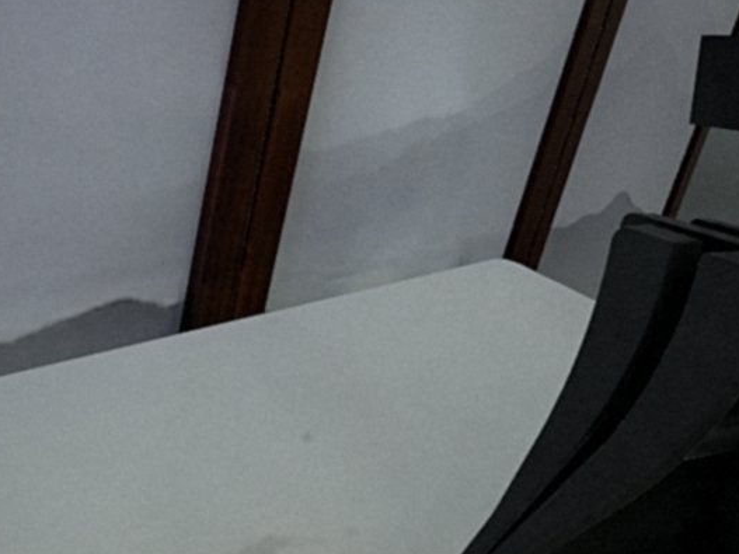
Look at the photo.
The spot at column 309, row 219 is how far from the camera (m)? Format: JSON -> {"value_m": 0.752}
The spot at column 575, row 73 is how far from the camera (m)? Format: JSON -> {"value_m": 0.986}
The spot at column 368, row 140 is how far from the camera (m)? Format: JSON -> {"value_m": 0.766}
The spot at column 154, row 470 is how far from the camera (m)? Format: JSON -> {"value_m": 0.436}
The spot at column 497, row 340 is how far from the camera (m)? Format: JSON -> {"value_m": 0.701}
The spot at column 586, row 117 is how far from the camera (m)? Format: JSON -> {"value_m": 1.057}
